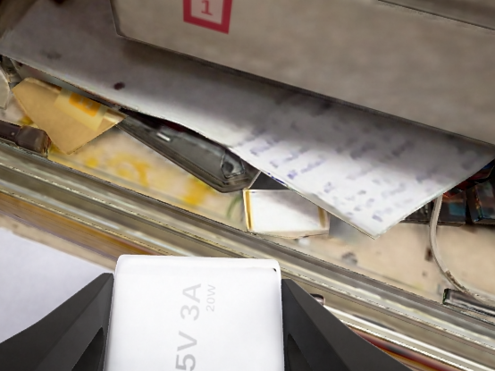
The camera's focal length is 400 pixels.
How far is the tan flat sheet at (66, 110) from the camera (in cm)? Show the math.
Actual size ≈ 2.6 cm
Endpoints: (52, 143), (74, 93)
Size in the image = √((74 − 52)² + (143 − 93)²) = 55 px
Distance = focal length × actual size / size in the image = 400 × 2.6 / 55 = 18.9 cm
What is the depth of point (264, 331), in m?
0.105
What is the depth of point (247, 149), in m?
0.161
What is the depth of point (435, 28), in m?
0.113
